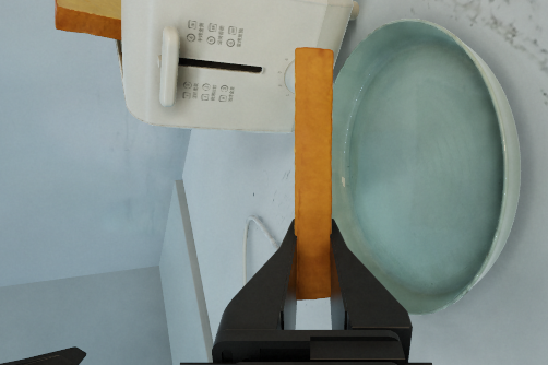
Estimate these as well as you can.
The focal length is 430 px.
If I want the jaws centered on the white power cord located at <243, 262> vertically in the wrist view, how far up or down do I go in inches?
=> 9.1 in down.
gripper has to go left to reach the white power cord located at <243, 262>? True or false?
=> True.
How much further along its pointing direction must the tool tip go to reach the level of the white power cord located at <243, 262> in inches?
=> 12.6 in.
